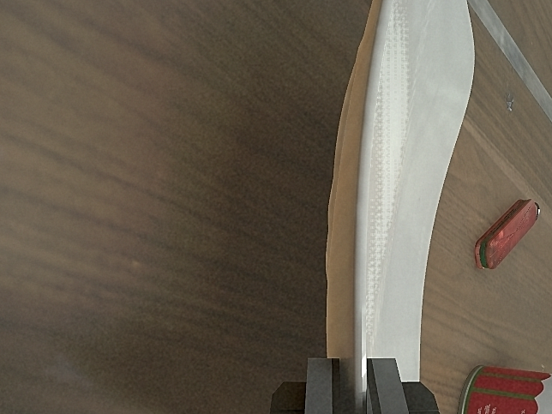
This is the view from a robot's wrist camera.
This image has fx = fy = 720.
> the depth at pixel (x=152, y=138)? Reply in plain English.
The distance from the camera to pixel (x=152, y=138) is 23.4 cm.
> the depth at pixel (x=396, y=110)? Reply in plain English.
The distance from the camera to pixel (x=396, y=110) is 27.3 cm.
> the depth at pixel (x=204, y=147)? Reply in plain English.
The distance from the camera to pixel (x=204, y=147) is 25.3 cm.
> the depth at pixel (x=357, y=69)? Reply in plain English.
The distance from the camera to pixel (x=357, y=69) is 17.1 cm.
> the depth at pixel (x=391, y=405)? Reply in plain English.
The distance from the camera to pixel (x=391, y=405) is 13.2 cm.
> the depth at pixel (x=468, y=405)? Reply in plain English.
The distance from the camera to pixel (x=468, y=405) is 41.3 cm.
